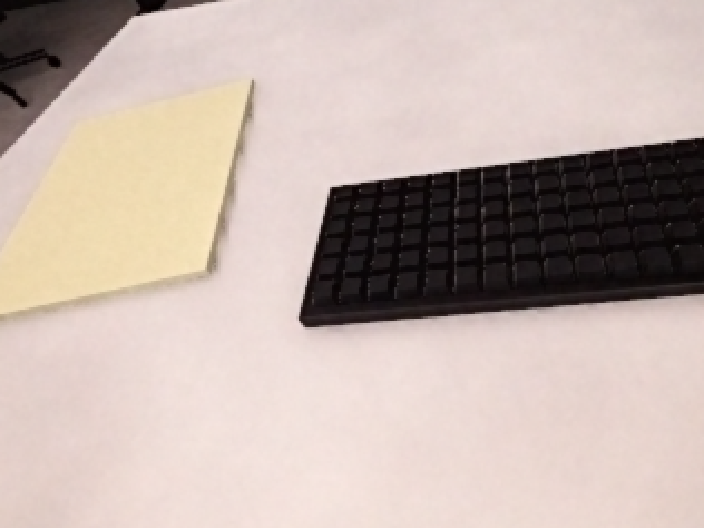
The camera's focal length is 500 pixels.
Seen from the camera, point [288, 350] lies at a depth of thirty-four centimetres.
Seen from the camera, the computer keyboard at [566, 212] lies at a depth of thirty-two centimetres.
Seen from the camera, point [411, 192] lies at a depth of thirty-eight centimetres.
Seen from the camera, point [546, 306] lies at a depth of twenty-nine centimetres.
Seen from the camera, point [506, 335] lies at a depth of twenty-nine centimetres.
